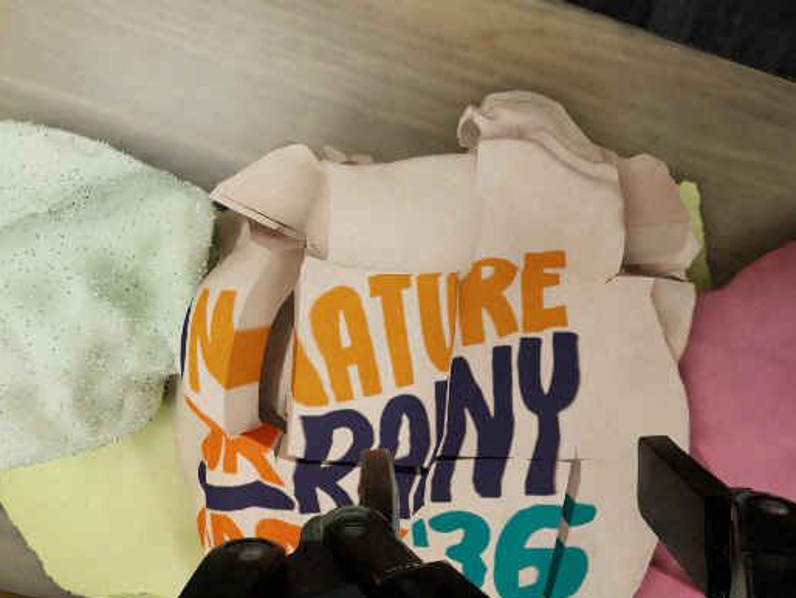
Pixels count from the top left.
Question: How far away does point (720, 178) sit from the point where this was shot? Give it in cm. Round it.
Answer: 31

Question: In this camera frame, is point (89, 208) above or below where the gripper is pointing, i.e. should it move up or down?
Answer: up

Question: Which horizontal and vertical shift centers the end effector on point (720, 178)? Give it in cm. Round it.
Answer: right: 13, up: 8

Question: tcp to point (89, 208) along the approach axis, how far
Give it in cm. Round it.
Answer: 7

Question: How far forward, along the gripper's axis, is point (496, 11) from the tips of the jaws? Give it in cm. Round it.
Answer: 16

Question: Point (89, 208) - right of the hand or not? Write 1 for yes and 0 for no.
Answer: 0

